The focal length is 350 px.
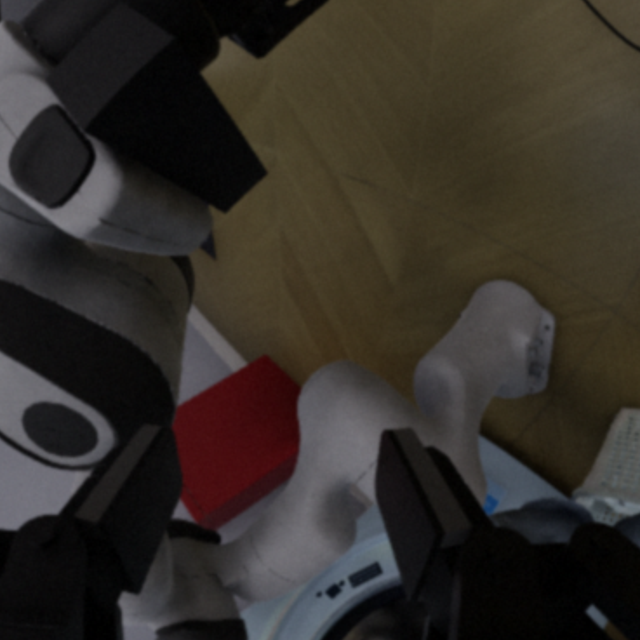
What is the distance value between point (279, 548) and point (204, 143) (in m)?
0.398

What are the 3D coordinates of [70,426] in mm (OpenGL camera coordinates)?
(-92, -41, -102)

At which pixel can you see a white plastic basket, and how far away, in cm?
(600, 493), 29.6 cm

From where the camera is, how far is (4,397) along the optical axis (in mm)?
86

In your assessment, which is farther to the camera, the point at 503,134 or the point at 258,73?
the point at 258,73

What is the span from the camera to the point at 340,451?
33.9 centimetres

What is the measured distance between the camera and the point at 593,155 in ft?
1.049

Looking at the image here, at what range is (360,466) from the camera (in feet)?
1.080

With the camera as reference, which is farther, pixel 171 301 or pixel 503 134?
pixel 503 134

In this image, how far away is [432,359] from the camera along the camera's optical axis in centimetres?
42.3

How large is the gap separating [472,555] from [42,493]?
171.6 cm

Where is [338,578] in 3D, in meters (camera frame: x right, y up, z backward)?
(0.039, -0.430, -0.468)

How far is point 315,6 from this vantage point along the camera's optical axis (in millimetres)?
133

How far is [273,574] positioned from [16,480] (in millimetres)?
1550

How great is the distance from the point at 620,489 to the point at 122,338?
533 mm

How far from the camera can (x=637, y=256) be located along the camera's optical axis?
1.079ft

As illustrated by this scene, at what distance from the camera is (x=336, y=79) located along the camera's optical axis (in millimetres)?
555

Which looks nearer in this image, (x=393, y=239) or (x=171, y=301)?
(x=171, y=301)
